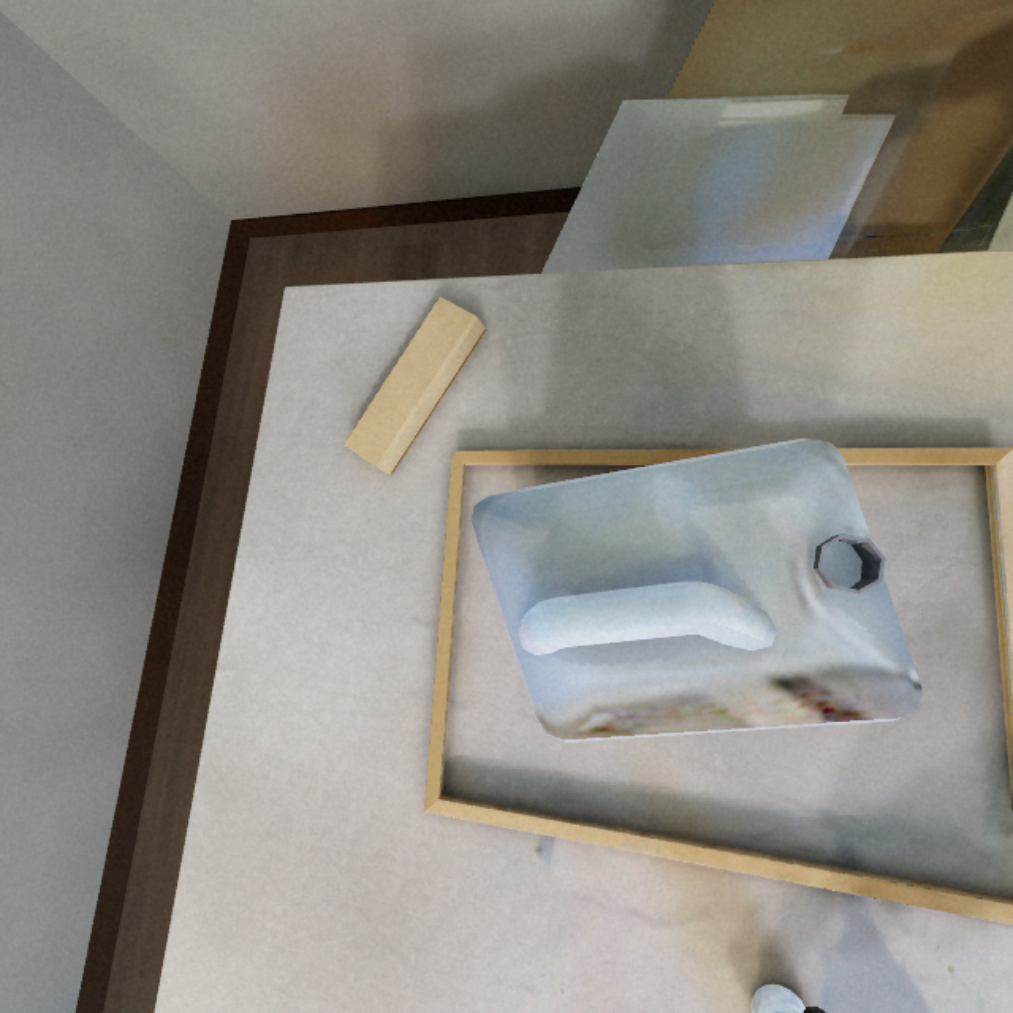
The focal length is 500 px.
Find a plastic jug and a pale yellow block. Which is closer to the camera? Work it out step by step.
Plastic jug: pixel (624, 611), depth ≈ 19.8 cm
Pale yellow block: pixel (421, 364), depth ≈ 48.3 cm
Depths: 19.8 < 48.3
Closer: plastic jug
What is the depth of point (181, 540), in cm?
158.8
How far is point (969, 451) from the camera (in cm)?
36.2
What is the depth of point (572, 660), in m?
0.228
